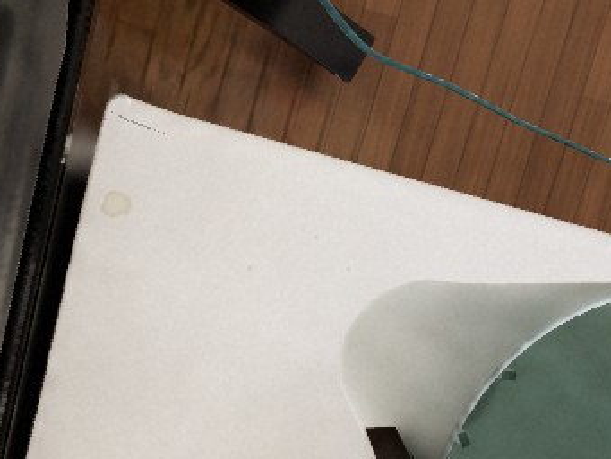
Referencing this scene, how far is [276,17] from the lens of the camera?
43.44 inches

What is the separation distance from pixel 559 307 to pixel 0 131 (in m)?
0.22

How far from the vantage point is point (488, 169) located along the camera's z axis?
134.2 centimetres

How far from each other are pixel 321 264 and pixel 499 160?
1.05 m

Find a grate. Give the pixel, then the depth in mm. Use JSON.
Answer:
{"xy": [31, 42], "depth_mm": 288}

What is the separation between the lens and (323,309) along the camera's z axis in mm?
354

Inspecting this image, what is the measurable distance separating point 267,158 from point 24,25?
4.32 inches

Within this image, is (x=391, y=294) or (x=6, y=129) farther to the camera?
(x=6, y=129)

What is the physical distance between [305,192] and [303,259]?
0.03 metres

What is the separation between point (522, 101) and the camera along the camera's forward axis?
134.2cm

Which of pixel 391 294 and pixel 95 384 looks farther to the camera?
pixel 95 384

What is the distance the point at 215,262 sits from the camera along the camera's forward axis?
1.127 ft

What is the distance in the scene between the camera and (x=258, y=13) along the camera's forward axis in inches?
43.26

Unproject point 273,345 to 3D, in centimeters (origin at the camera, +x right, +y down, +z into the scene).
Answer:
(-1.5, 5.2, 35.2)

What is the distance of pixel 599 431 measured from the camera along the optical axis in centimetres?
22.0

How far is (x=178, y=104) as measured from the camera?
123.9 centimetres

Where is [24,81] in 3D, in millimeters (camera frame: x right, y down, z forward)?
(-102, -53, 289)

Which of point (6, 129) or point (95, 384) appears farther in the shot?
point (95, 384)
